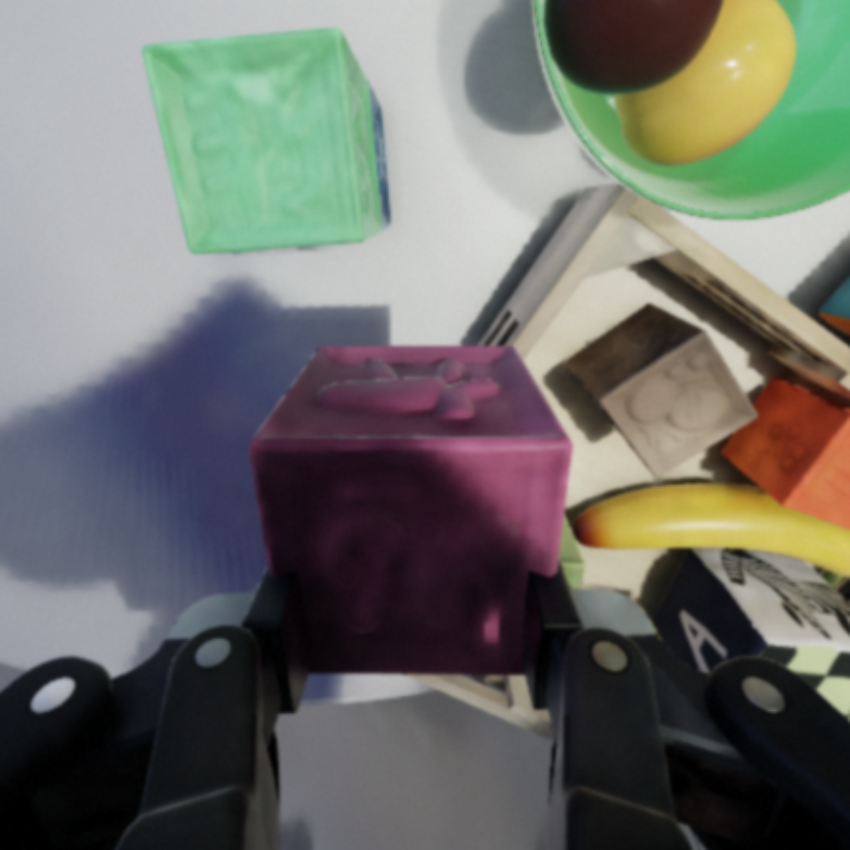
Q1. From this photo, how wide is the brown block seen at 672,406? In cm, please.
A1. 5.5

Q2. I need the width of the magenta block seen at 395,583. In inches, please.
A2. 2.1

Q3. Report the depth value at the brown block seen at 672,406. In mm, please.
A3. 216

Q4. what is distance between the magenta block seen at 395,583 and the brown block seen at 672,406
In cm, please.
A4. 17.7

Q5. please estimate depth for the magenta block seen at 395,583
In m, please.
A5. 0.087

